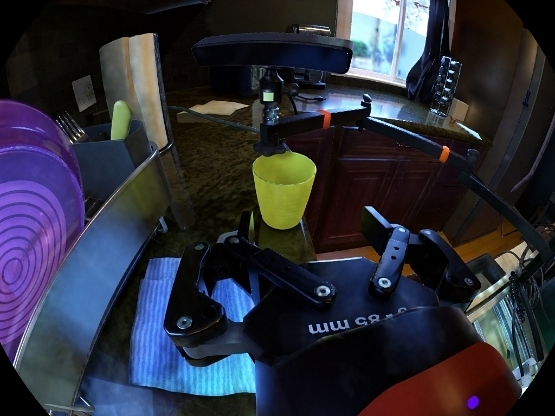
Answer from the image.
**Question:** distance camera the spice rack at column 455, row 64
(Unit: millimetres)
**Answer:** 701 millimetres.

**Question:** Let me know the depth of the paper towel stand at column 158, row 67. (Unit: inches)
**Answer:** 13.7 inches.

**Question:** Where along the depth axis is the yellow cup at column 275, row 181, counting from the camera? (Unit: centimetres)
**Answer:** 30.1 centimetres.

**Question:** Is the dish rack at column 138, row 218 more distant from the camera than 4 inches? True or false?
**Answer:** True.

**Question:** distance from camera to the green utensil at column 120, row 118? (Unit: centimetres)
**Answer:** 14.0 centimetres.

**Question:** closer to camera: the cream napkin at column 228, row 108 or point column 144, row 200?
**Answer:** Point column 144, row 200.

